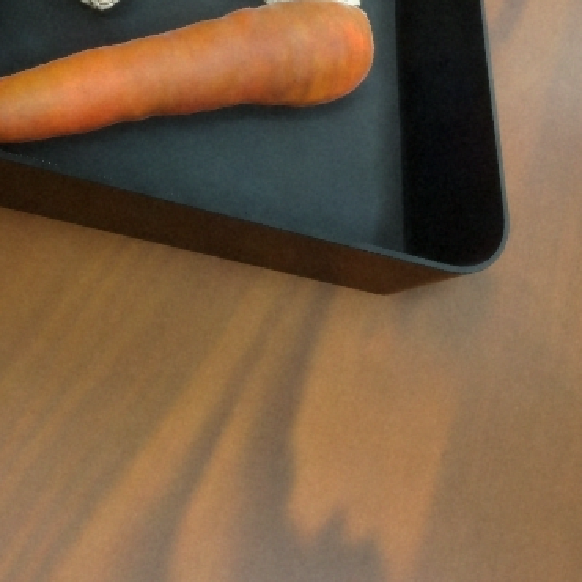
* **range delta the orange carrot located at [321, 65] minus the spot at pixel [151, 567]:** 4.5 cm.
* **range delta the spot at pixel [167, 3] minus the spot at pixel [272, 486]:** 3.9 cm.
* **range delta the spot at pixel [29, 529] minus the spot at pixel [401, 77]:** -11.7 cm.
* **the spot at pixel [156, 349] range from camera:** 22.0 cm.
